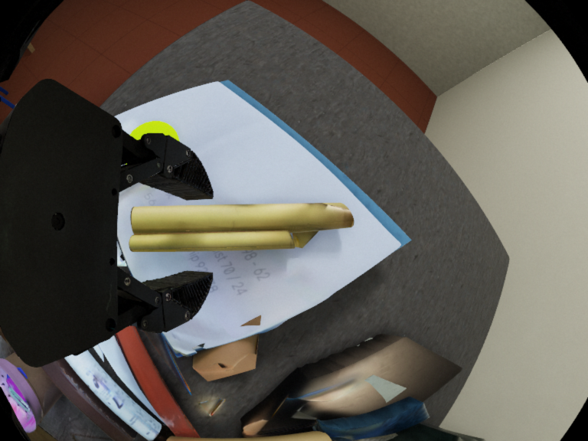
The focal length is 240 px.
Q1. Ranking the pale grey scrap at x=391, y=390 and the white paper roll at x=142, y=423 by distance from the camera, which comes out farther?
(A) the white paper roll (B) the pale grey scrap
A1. (B)

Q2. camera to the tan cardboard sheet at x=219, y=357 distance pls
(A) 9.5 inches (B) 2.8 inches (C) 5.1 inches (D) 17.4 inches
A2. (A)

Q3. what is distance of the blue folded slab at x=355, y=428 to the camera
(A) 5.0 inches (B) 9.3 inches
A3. (B)

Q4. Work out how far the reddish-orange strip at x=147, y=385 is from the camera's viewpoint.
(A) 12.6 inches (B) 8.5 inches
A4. (B)

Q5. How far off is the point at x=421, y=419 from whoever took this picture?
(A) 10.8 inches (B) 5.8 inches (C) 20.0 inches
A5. (A)

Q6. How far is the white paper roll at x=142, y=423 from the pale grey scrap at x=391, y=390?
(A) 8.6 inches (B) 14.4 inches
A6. (B)

